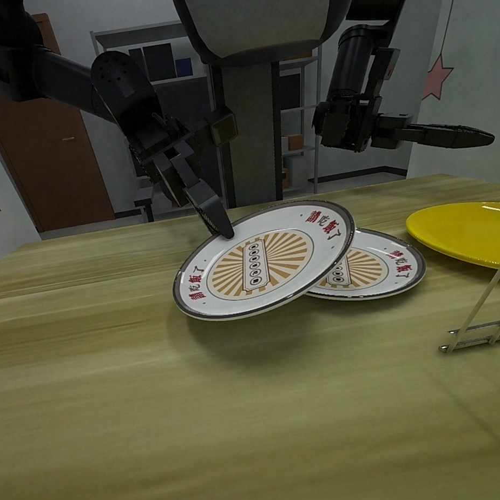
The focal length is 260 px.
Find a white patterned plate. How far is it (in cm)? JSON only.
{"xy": [238, 272], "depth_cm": 25.6}
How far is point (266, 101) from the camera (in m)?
0.564
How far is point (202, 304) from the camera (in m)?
0.230
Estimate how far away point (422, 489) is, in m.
0.131
